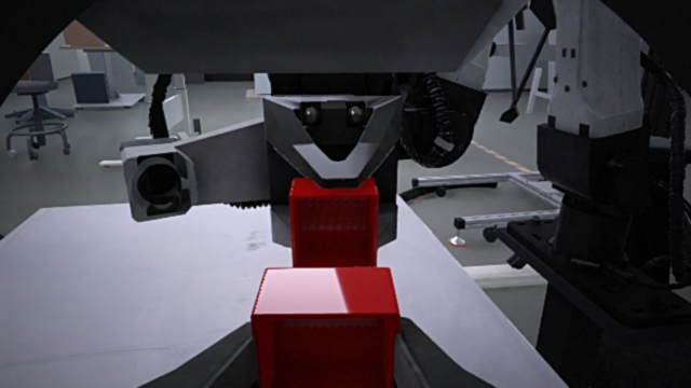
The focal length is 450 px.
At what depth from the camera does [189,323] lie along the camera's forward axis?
369 millimetres

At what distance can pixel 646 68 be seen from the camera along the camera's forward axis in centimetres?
40.5

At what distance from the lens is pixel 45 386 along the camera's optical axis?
30.2cm

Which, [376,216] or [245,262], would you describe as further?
[245,262]

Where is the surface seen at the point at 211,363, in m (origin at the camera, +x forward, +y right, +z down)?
(0.077, -0.023, 0.029)

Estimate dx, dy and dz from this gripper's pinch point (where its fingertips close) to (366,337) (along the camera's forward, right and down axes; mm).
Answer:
(5, 10, 1)

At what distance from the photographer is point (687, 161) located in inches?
24.29

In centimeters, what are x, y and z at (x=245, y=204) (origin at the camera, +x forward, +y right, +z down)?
(27.2, -6.1, 0.6)

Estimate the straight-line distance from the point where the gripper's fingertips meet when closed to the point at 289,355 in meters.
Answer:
0.01

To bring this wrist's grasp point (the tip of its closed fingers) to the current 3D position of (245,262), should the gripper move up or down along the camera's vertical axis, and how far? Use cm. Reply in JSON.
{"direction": "down", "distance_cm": 3.6}

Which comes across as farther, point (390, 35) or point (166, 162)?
point (166, 162)

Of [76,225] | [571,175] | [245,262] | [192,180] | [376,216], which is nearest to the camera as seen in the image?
[376,216]

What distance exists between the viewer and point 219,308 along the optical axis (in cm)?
38.9

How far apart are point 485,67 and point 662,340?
26.7 centimetres

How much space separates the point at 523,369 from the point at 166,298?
11.96 inches

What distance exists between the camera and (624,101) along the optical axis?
1.194ft

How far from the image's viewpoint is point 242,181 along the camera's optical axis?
24.9 cm

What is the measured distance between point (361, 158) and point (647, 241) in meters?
0.66

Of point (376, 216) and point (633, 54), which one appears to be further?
point (633, 54)

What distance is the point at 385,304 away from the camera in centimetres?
9.5

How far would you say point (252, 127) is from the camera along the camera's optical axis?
0.24 metres

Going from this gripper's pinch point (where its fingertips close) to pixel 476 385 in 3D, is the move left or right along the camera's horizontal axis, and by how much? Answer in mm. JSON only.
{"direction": "right", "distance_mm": 24}

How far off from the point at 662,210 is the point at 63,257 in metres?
0.78

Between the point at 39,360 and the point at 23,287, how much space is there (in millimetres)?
126

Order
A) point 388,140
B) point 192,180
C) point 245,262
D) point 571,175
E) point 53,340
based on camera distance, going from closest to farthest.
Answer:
point 388,140 < point 192,180 < point 53,340 < point 571,175 < point 245,262

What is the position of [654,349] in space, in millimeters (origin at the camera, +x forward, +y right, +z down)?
(566, 393, 198)

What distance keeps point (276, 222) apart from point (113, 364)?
0.20m
